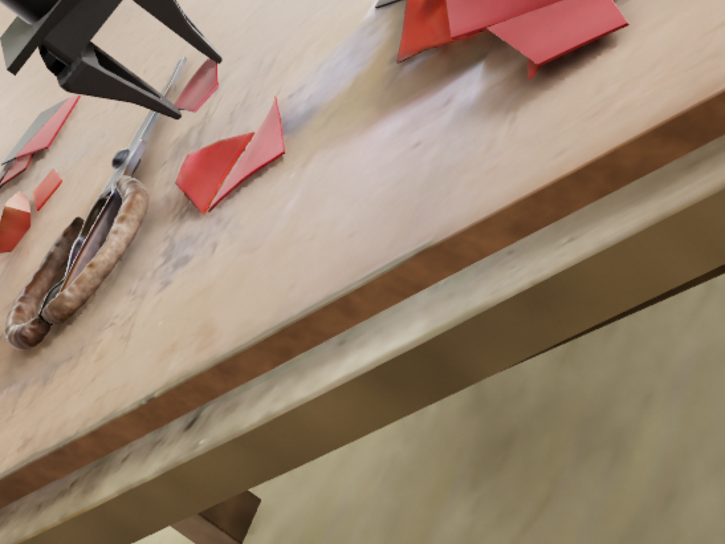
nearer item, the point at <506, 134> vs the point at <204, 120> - The point at <506, 134>.
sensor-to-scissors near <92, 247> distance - 4.8 ft.
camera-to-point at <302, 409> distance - 3.7 ft.
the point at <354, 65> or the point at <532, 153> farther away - The point at <354, 65>.
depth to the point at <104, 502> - 4.1 ft.
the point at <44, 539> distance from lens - 4.3 ft.
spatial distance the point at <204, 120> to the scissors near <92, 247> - 0.3 ft.
